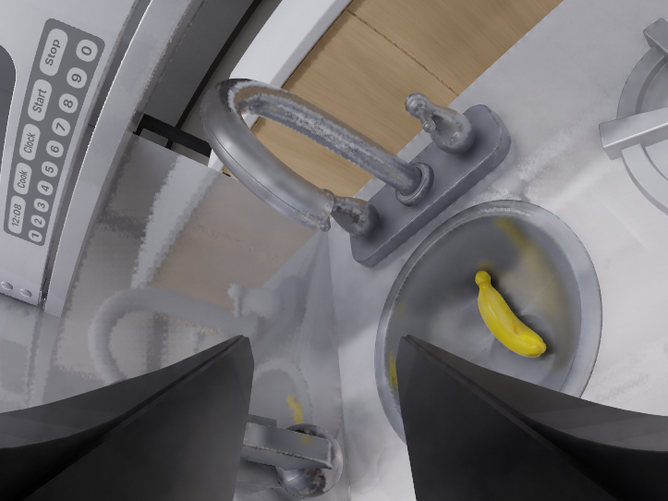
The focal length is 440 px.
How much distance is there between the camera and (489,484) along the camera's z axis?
0.146ft

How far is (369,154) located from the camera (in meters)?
0.28

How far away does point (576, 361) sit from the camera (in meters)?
0.17

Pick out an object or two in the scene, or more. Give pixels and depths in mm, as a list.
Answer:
- tap knob (450, 128): 261 mm
- tap spout (308, 197): 178 mm
- microwave door (10, 0): 89 mm
- yellow banana (516, 331): 257 mm

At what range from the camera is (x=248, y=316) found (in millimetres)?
296

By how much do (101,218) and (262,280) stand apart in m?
0.13

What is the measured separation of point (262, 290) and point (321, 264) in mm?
76

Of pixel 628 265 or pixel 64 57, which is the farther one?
pixel 628 265

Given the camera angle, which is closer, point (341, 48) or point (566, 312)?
point (566, 312)

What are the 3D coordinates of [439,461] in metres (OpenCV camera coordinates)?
(0.018, 0.035, 0.065)

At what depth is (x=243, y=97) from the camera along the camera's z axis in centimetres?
20.7

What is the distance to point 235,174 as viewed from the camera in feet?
0.59

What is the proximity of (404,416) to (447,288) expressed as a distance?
8.61 inches

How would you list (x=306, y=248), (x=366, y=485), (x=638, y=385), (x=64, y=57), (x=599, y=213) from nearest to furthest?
(x=64, y=57) → (x=638, y=385) → (x=599, y=213) → (x=366, y=485) → (x=306, y=248)

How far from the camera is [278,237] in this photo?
1.201 feet

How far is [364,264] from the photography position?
0.34 meters

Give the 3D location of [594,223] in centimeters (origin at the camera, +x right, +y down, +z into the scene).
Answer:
(13.2, -1.6, 19.5)

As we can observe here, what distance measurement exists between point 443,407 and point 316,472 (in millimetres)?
182
